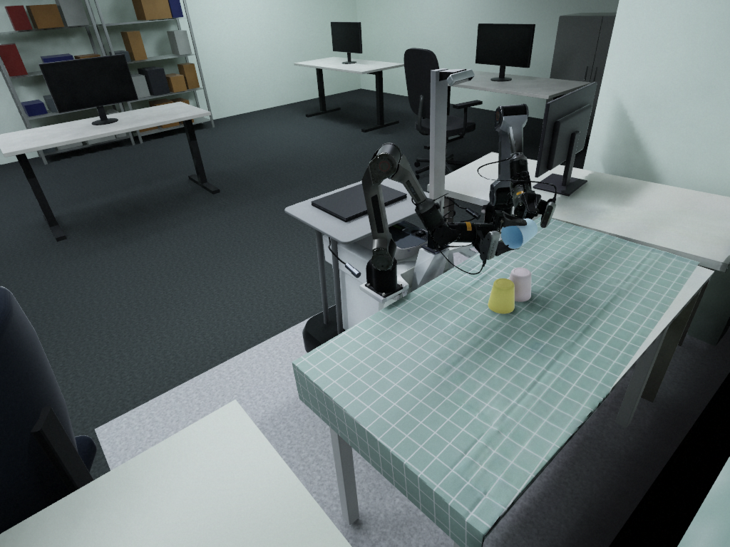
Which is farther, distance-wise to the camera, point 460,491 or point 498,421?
point 498,421

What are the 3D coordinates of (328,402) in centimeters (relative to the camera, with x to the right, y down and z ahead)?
(-8.9, 31.2, 108.5)

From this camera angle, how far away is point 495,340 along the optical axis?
1199mm

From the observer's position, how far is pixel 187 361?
2266 millimetres

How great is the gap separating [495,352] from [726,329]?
1.770m

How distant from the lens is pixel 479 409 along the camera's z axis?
3.311 feet

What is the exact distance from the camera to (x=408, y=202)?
1.796 meters

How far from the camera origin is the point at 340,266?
1863 millimetres

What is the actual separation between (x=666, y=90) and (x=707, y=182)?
1.423 ft

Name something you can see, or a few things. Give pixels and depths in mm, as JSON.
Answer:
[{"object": "blue cup", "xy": [510, 236], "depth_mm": 1293}, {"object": "laptop", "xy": [354, 201], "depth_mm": 1783}, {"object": "monitor", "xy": [564, 120], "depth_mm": 1809}, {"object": "yellow cup", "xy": [505, 298], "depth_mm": 1269}]

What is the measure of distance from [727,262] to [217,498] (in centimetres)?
164.8

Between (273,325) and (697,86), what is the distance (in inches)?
88.10

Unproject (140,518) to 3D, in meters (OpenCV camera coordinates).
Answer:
(-0.419, 0.458, 0.837)

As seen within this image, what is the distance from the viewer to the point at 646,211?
5.882 feet

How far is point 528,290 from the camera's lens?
132.4 cm

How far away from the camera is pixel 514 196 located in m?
1.414

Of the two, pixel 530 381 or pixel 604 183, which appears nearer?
pixel 530 381
